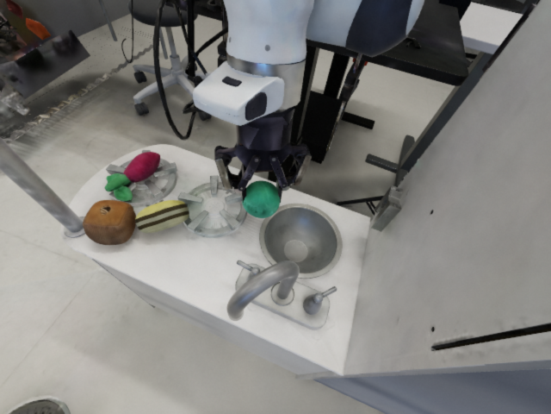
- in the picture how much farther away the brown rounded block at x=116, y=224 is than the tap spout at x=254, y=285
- about 14.7 cm
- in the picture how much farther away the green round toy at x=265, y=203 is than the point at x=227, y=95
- about 15.8 cm
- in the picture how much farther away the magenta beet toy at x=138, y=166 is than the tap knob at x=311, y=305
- about 9.4 cm
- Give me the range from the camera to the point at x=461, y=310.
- about 17.7 cm
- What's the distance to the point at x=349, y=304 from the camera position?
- about 41.3 cm
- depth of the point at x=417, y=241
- about 28.0 cm
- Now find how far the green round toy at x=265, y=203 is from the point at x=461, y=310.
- about 27.5 cm
